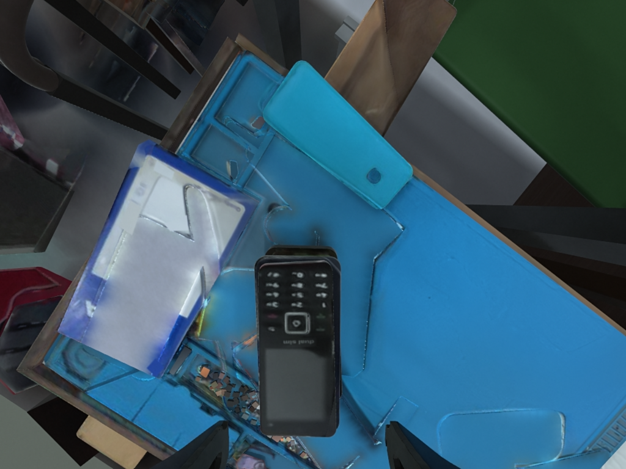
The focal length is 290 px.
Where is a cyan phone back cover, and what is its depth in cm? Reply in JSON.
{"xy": [321, 118], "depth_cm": 23.2}
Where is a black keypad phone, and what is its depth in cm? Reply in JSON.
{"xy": [285, 358], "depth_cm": 19.9}
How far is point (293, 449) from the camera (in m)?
0.275
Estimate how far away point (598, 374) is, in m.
0.272
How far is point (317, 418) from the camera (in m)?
0.205
